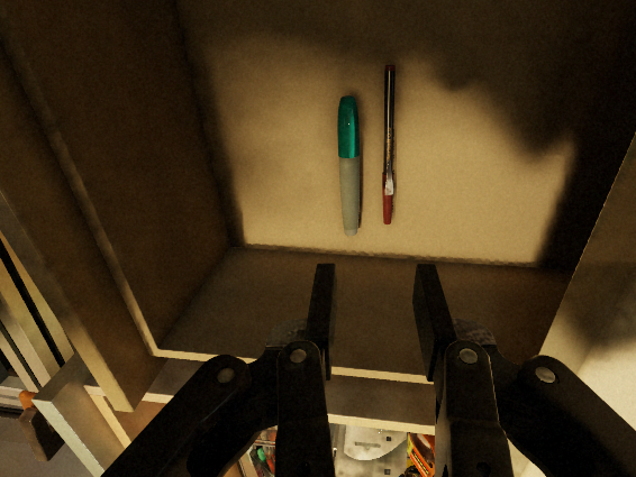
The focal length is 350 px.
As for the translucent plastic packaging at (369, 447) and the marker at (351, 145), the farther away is the translucent plastic packaging.
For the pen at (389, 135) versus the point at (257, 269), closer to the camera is the pen at (389, 135).
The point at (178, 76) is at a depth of 30.7 centimeters.
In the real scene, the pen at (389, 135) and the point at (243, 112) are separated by 13.7 centimeters, point to point.
